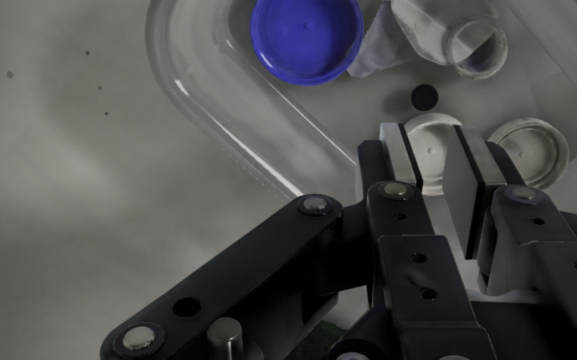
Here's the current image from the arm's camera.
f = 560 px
How far is the black stopper laterally from where the fingertips are? (Unit: cm)
Answer:
1.0 centimetres to the right.
Please tell me how far I should go up or down in the gripper's own frame to center on the surface at [406, 22]. (Unit: cm)
Answer:
Jog 2.6 centimetres up.
How far across, left or right, is the surface at [431, 150] from the jaws? (Unit: cm)
Answer:
From here, 1.5 centimetres to the right.
Given the gripper's current pointing direction, how far ahead of the fingertips is the surface at [487, 52]? (Unit: cm)
Answer:
Roughly 5.8 centimetres.
Determine whether the gripper is lined up with the surface at [487, 52] to a tolerance of 5 centimetres. Answer yes or no.
Answer:
yes
L/R offset to the surface at [406, 22] from the tips? (Unit: cm)
Answer:
Should be 0.1 centimetres to the left.
How far forward along the gripper's axis does the black stopper sit relative to the gripper's fingertips? (Unit: cm)
Answer:
About 5.0 centimetres, forward only.
